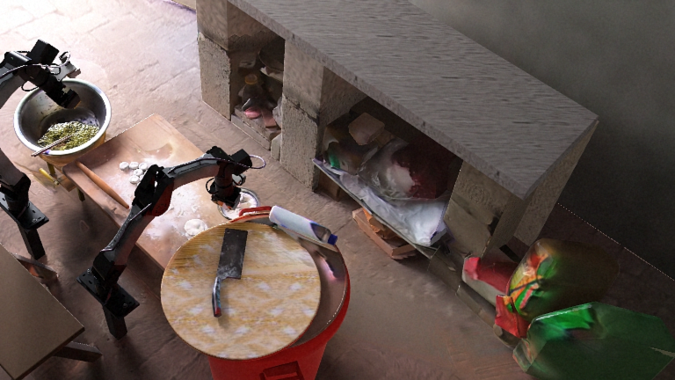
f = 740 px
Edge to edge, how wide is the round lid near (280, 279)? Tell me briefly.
Around 45 cm across.
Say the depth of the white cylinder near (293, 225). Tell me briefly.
Looks like 222 cm.
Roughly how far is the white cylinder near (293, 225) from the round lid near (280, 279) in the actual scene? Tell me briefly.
I get 18 cm.
